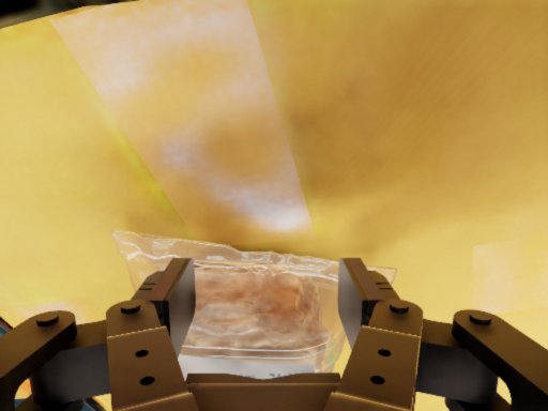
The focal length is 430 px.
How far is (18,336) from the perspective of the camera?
0.323 ft

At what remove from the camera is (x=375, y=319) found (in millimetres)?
106

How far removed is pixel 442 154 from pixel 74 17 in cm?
12.1

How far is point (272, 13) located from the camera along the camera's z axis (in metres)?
0.117

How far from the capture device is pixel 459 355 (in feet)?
0.340

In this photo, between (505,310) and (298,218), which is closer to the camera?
(298,218)

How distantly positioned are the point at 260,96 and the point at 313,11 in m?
0.029

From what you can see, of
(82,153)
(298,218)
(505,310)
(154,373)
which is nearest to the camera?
(154,373)

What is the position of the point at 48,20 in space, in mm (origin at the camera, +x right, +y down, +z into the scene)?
(-62, -50, 118)

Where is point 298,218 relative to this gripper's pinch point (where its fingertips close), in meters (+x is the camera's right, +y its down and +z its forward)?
(0.012, -0.024, 0.014)

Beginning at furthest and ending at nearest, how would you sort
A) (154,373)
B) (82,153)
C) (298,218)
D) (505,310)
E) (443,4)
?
(505,310) → (298,218) → (82,153) → (443,4) → (154,373)

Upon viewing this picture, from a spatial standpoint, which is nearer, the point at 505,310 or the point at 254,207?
the point at 254,207

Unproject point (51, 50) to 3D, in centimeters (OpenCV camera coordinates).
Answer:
(-6.4, -4.4, 12.4)

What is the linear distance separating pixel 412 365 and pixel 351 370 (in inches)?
0.46

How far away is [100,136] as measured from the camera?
143mm

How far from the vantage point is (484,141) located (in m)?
0.145

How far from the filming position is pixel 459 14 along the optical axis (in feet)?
0.385

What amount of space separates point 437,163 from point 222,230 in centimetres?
8.4

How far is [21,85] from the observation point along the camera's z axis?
0.131 m

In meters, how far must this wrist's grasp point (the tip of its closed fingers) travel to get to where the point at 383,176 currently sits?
0.057

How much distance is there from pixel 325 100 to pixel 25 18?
0.286 feet

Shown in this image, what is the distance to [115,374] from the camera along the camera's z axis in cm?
7.7

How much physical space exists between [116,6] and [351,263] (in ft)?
0.342

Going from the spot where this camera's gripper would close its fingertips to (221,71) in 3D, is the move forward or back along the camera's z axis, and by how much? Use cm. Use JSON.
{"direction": "back", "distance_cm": 2.6}

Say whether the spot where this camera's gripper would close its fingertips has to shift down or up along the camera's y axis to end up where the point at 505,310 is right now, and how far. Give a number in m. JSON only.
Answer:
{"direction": "down", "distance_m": 0.022}

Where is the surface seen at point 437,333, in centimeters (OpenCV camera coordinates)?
(4.1, 3.2, 11.0)
